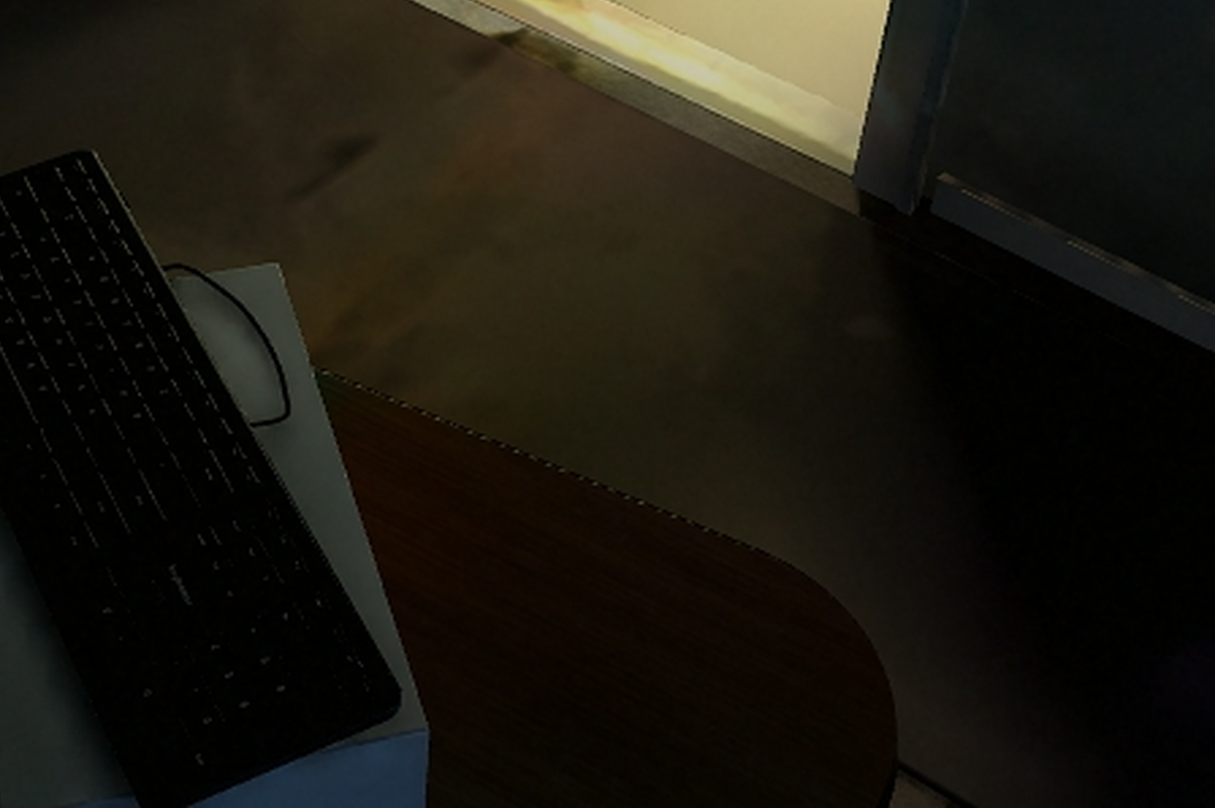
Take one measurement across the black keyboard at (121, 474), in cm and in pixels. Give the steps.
Physical size ≈ 13.6 cm
Endpoints: (11, 525), (246, 417)
Apparent size = √((246 - 11)² + (525 - 417)²) = 259 px
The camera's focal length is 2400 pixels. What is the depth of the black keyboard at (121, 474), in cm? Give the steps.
Depth = focal length · physical size / apparent size = 2400 · 13.6 / 259 = 126.0 cm
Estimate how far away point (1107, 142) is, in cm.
281.9
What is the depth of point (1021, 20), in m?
2.797
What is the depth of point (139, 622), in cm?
121.1
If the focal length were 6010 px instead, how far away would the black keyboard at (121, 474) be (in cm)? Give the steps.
Depth = focal length · physical size / apparent size = 6010 · 13.6 / 259 = 315.6 cm
